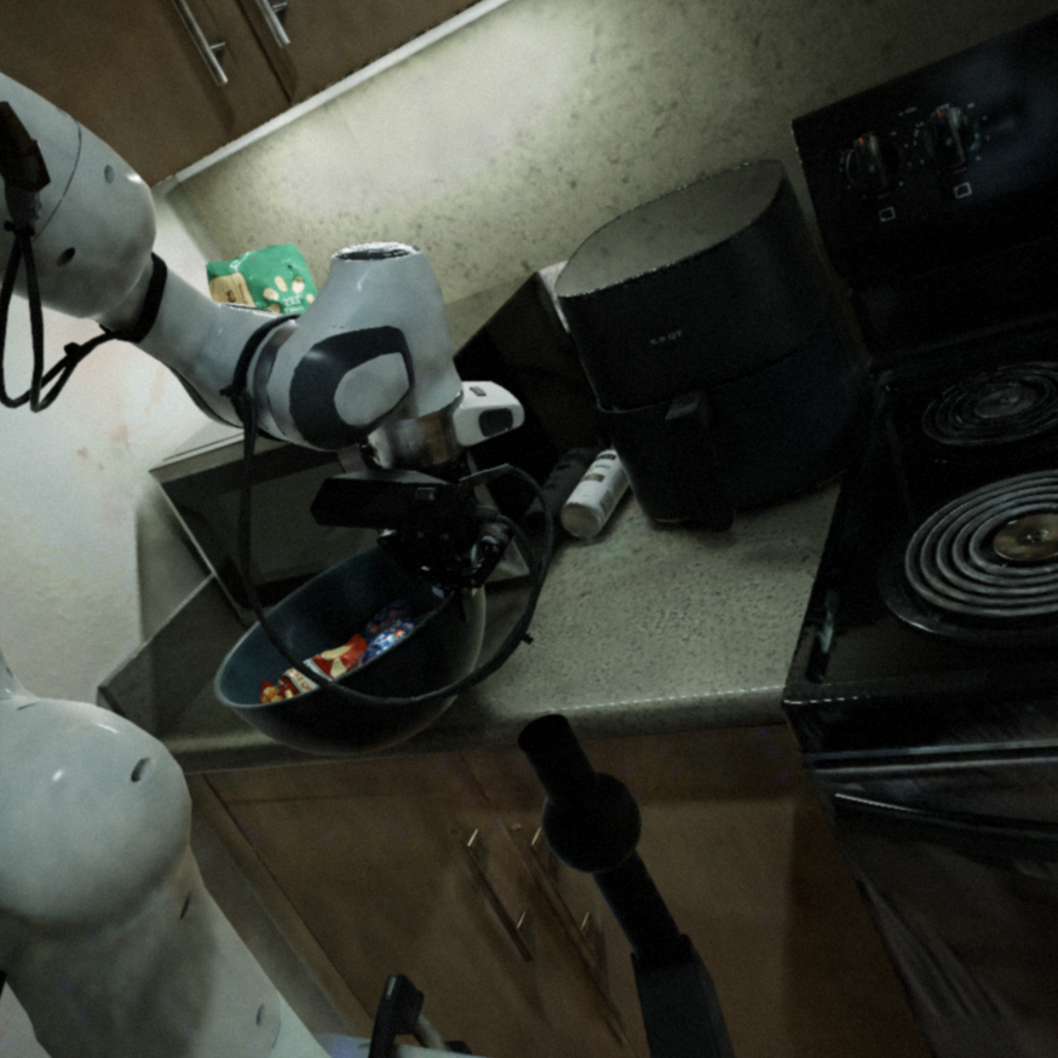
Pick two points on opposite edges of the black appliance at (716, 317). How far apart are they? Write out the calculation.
True size ≈ 27.6 cm
Endpoints: (587, 371), (828, 272)
Apparent size = √((828 − 587)² + (371 − 272)²) = 261 px
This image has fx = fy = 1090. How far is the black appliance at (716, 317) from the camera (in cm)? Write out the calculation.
Depth = focal length × true size ÷ apparent size = 1090 × 27.6 ÷ 261 = 115.3 cm
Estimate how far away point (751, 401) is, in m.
1.10
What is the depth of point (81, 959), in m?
0.49
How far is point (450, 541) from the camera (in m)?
0.95
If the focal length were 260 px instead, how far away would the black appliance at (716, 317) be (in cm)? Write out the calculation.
Depth = focal length × true size ÷ apparent size = 260 × 27.6 ÷ 261 = 27.5 cm
